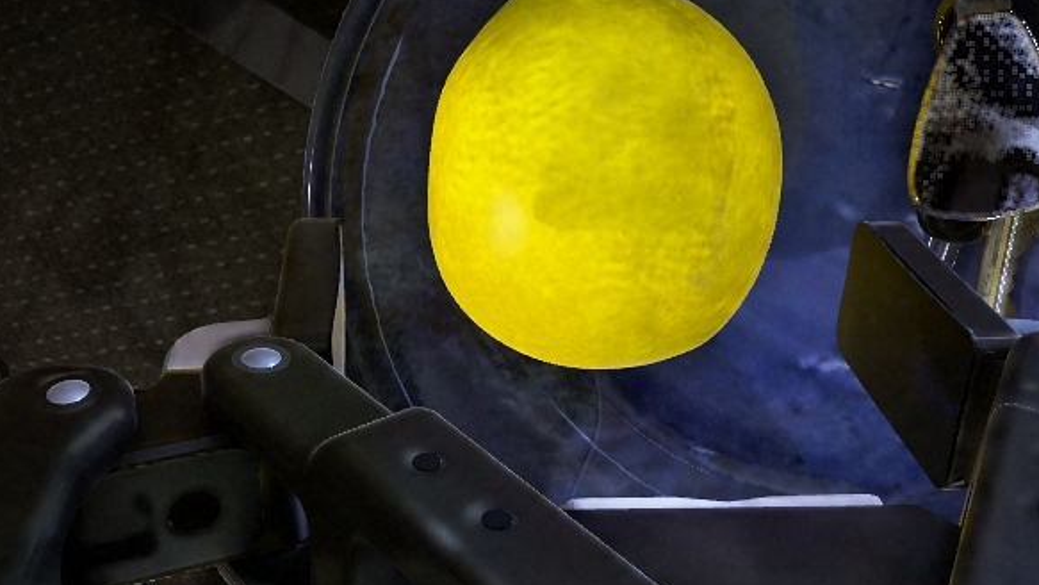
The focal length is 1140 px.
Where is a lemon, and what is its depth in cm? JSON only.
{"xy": [606, 152], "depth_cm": 18.0}
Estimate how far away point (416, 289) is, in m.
0.235
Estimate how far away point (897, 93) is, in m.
0.226
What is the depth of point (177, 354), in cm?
12.8
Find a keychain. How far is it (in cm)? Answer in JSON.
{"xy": [986, 109], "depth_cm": 20.8}
